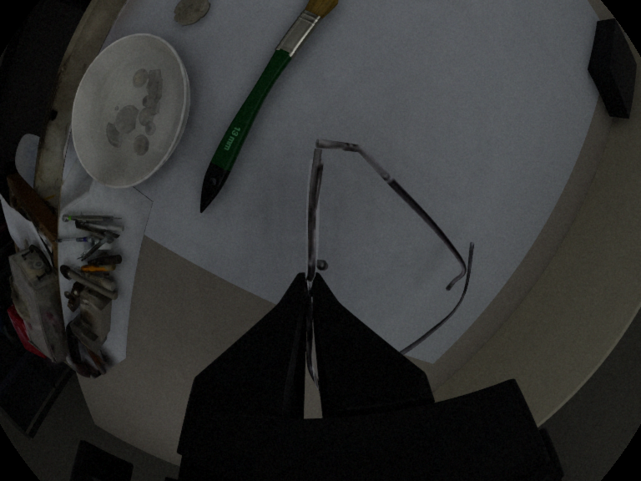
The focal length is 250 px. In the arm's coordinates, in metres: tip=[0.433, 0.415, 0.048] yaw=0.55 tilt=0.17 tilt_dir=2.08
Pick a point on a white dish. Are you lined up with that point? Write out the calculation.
White dish: at (143, 70)
Spot straight below the gripper: (307, 233)
Error right in the image ≈ -0.110 m
Error up in the image ≈ 0.125 m
Image right, in the arm's axes = (cos(yaw), sin(yaw)) = (cos(0.55), sin(0.55)) = (0.853, 0.523)
Image up, in the arm's axes = (-sin(yaw), cos(yaw)) = (-0.523, 0.853)
Move = error right × image right + error up × image up = -0.110 × (0.853, 0.523) + 0.125 × (-0.523, 0.853) = (-0.159, 0.049) m
Goal = tip + move = (0.433, 0.415) + (-0.159, 0.049) = (0.274, 0.464) m
Distance to move = √((-0.159)² + 0.049²) = 0.166 m
Lined up (within 0.02 m)? 0.166 ≥ 0.02, so no
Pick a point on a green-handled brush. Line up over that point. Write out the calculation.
Green-handled brush: at (276, 64)
Spot straight below the gripper: (307, 233)
Error right in the image ≈ -0.017 m
Error up in the image ≈ 0.111 m
Image right, in the arm's axes = (cos(yaw), sin(yaw)) = (cos(0.55), sin(0.55)) = (0.853, 0.523)
Image up, in the arm's axes = (-sin(yaw), cos(yaw)) = (-0.523, 0.853)
Move = error right × image right + error up × image up = -0.017 × (0.853, 0.523) + 0.111 × (-0.523, 0.853) = (-0.073, 0.086) m
Goal = tip + move = (0.433, 0.415) + (-0.073, 0.086) = (0.360, 0.501) m
Distance to move = √((-0.073)² + 0.086²) = 0.113 m
Lined up before moving (within 0.02 m)? 0.113 ≥ 0.02, so no
